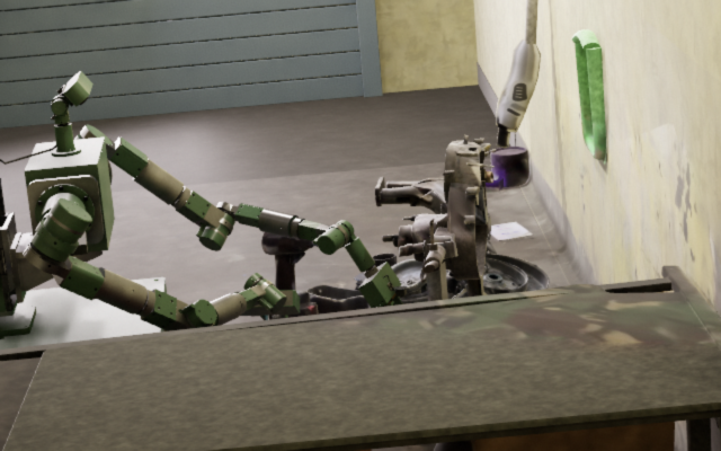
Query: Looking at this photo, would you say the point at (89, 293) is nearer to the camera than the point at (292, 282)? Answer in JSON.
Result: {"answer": true}
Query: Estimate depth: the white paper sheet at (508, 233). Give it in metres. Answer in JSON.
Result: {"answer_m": 5.35}
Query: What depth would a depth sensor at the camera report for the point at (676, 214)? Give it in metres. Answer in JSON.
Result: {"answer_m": 3.50}
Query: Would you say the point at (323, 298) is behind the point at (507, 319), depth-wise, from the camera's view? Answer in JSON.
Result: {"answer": true}
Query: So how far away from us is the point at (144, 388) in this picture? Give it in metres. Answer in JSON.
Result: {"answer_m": 3.08}
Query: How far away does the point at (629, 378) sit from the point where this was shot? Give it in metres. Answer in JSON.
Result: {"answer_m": 2.92}
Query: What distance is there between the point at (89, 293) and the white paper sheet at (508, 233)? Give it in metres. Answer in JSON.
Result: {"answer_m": 1.91}
